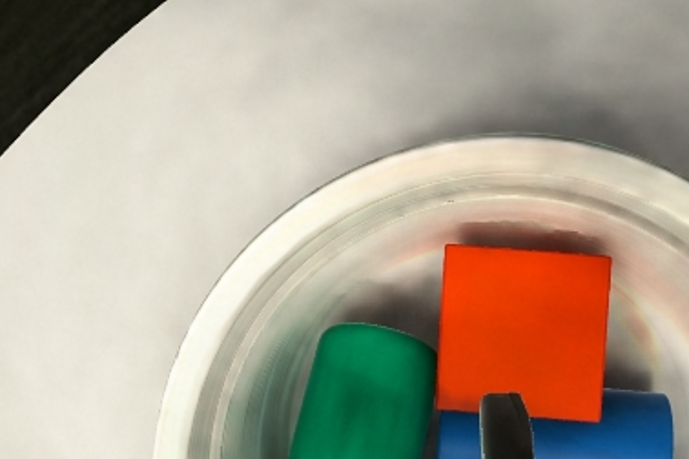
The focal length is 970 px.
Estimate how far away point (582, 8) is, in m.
0.26
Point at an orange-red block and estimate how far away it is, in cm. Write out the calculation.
Location: (503, 312)
Edges: (439, 326), (606, 339)
Size in pixels = sqrt((606 - 439)^2 + (339 - 326)^2) = 168 px
Real size ≈ 4.0 cm
Depth = focal length * real size / size in pixels = 970 * 4.0 / 168 = 23.1 cm
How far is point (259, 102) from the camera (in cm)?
26.0
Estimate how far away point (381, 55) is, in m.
0.26
